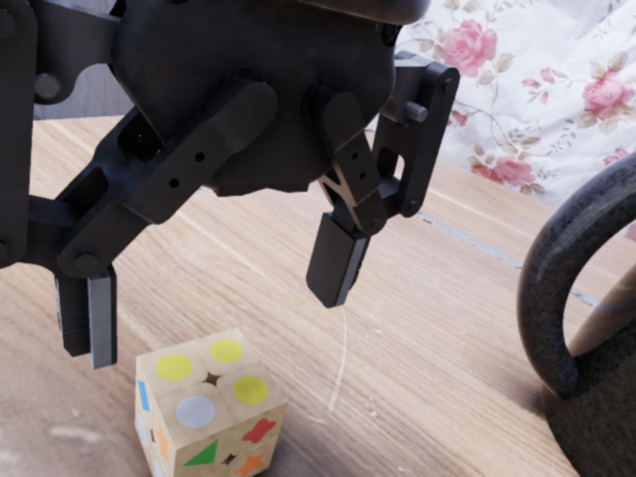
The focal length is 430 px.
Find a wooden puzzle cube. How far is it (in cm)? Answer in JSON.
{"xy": [196, 407], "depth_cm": 17.1}
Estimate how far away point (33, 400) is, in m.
0.210
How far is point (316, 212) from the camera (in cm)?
46.0
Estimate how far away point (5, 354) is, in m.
0.228
